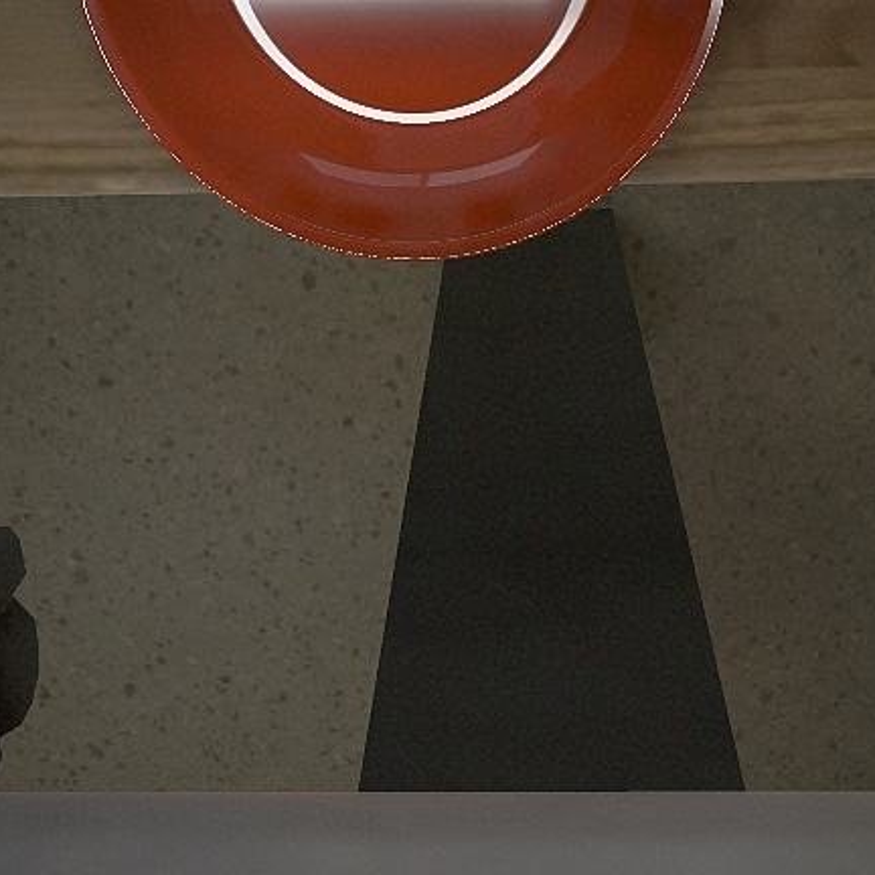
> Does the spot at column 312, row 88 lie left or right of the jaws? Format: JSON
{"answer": "left"}
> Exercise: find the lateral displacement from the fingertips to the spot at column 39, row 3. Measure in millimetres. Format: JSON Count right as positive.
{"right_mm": -132}
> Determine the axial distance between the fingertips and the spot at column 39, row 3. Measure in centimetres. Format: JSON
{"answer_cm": 29.3}
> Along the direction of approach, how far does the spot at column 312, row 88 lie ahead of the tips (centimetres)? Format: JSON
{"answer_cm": 29.1}
